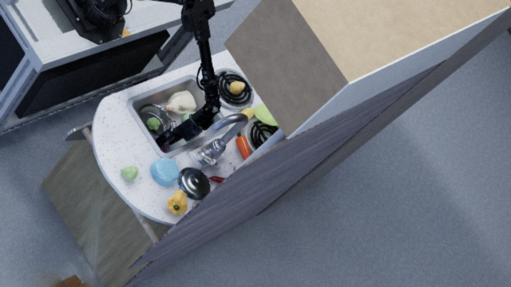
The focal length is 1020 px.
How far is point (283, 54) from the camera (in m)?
2.163
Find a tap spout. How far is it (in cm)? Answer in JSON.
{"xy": [221, 142], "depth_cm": 261.2}
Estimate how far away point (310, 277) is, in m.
3.393
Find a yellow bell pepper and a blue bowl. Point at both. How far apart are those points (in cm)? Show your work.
Yellow bell pepper: pixel (181, 206), depth ~ 252.0 cm
Blue bowl: pixel (162, 174), depth ~ 255.6 cm
Difference in the image plane ~ 9.4 cm
Depth difference = 255.6 - 252.0 = 3.6 cm
Straight-line distance = sqrt(difference in the image plane**2 + depth difference**2) = sqrt(9.4**2 + 3.6**2) = 10.1 cm
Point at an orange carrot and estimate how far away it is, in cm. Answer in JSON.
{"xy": [241, 142], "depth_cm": 273.6}
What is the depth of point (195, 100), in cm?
281.2
